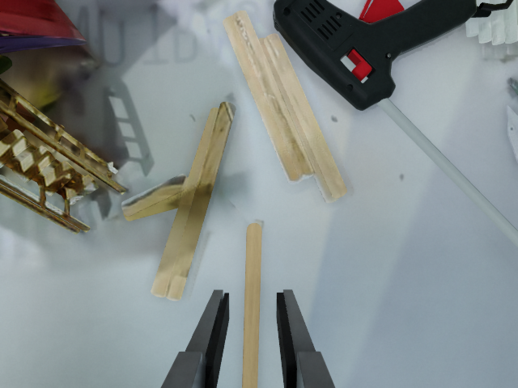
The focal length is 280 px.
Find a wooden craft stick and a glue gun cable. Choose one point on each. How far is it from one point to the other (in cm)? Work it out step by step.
Wooden craft stick: pixel (160, 194), depth ~ 19.5 cm
Glue gun cable: pixel (492, 8), depth ~ 17.7 cm
Offset across the image ~ 24.5 cm
Depth offset = 19.5 - 17.7 = 1.8 cm
Distance = sqrt(offset across the image**2 + depth offset**2) = sqrt(24.5**2 + 1.8**2) = 24.6 cm
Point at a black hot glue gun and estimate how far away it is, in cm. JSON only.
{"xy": [364, 72], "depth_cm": 17.8}
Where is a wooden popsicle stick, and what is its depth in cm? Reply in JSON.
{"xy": [252, 305], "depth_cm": 19.6}
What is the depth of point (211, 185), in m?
0.193
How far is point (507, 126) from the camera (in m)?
0.198
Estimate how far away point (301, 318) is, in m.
0.102
